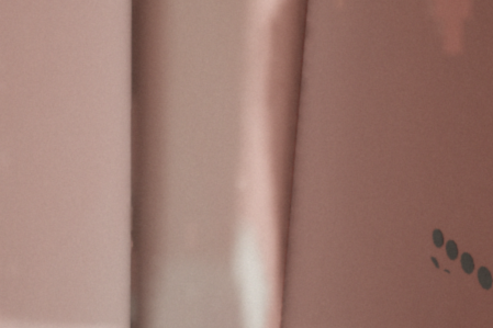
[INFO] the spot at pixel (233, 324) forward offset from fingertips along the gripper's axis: 0.089 meters
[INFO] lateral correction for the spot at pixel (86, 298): left
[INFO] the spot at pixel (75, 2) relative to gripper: 0.031 meters to the left; 0.048 meters up; 0.017 meters forward
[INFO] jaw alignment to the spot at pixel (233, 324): 0.009 meters to the right; 0.081 meters down
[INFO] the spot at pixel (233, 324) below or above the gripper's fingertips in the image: below
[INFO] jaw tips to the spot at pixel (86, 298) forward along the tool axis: 0.020 meters
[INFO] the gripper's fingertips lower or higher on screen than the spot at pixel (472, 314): higher
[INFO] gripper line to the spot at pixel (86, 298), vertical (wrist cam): 0.023 meters down
